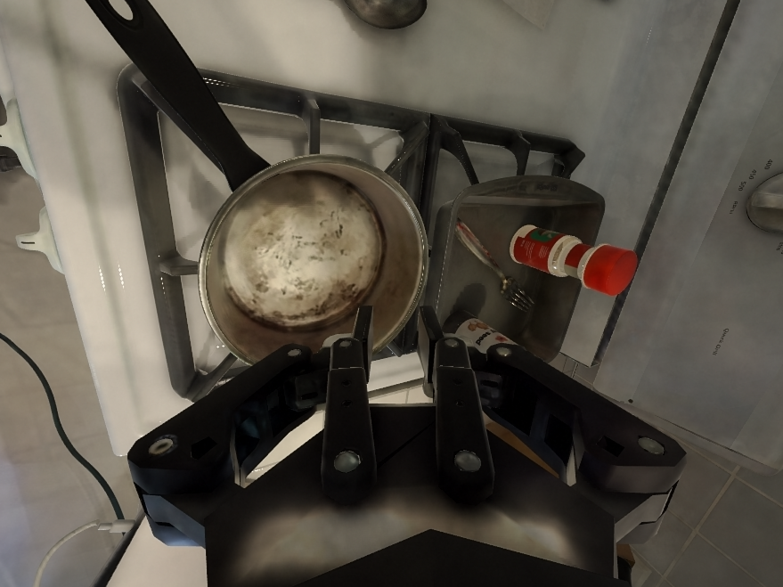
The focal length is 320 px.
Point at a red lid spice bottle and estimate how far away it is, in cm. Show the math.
Location: (552, 248)
Endpoints: (549, 273), (564, 234)
Size in pixels = sqrt((564 - 549)^2 + (273 - 234)^2) = 42 px
Real size ≈ 4.2 cm
Distance from the camera = focal length * real size / size in pixels = 320 * 4.2 / 42 = 32.0 cm
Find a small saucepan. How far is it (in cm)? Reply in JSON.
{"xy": [274, 284], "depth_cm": 26.3}
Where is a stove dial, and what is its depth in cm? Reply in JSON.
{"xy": [776, 207], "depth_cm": 27.3}
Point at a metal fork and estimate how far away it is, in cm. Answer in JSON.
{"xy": [468, 241], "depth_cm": 33.8}
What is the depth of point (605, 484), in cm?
7.4
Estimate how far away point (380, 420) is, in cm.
8.9
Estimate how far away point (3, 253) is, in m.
0.864
